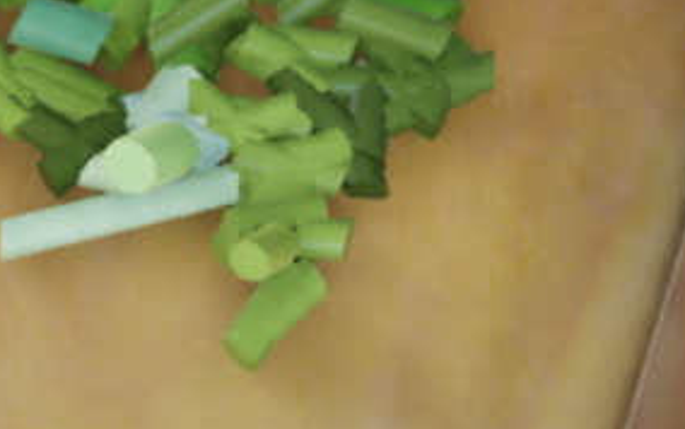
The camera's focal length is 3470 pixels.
For this image, determine the depth of the spot at (394, 162). In inches, please. Leave out the unit.
12.5
Looking at this photo, what's the depth of the spot at (131, 307), in inches? Leave out the unit.
12.2
Now find how far the spot at (394, 162) is from the spot at (42, 102). In inches, please. Leave out the unit.
1.3
How far off is the spot at (136, 46) from the spot at (131, 307), in inches? Leave out the unit.
1.1
